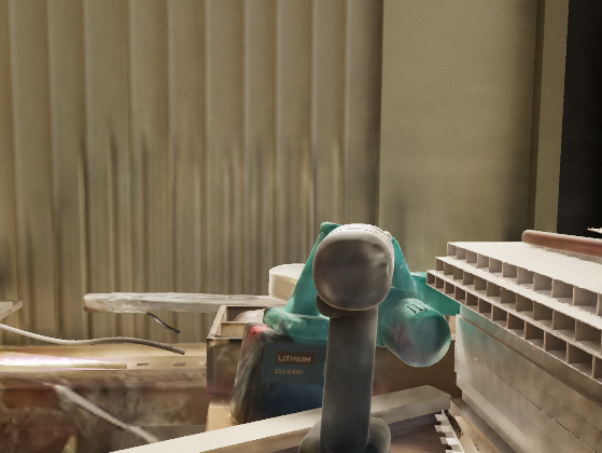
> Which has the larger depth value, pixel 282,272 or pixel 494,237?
pixel 494,237
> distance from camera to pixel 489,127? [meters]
approximately 1.78m
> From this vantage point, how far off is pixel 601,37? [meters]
approximately 1.77m
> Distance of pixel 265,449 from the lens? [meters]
approximately 0.61m
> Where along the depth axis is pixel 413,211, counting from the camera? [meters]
approximately 1.78m
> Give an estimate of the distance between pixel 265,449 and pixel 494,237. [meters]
approximately 1.37m
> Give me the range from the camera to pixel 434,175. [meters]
approximately 1.77m
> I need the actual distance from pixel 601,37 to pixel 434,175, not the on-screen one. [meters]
approximately 0.62m
